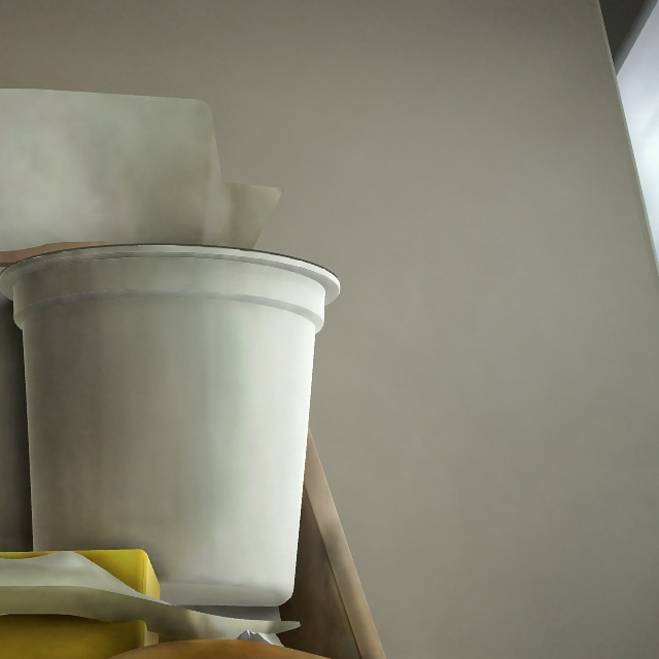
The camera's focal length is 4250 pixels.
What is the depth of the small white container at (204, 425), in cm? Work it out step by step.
Physical size ≈ 4.0 cm
Endpoints: (26, 398), (306, 441)
Size in pixels = √((306 − 26)² + (441 − 398)²) = 283 px
Depth = focal length × physical size ÷ size in pixels = 4250 × 4.0 ÷ 283 = 60.1 cm
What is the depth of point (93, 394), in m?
0.597
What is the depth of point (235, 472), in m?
0.595
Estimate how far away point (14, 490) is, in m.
0.621
